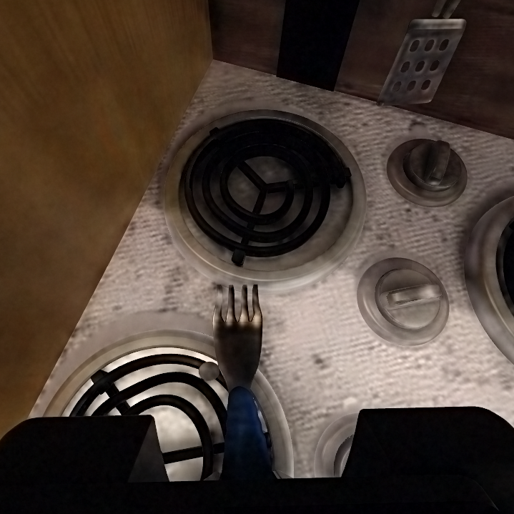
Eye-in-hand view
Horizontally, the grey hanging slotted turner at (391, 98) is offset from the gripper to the right.
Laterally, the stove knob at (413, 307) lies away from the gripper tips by 10cm right.
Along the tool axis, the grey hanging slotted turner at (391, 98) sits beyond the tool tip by 10cm.
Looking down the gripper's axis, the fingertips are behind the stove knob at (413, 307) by 7cm.
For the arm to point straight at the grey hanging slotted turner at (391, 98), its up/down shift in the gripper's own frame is 16cm up.
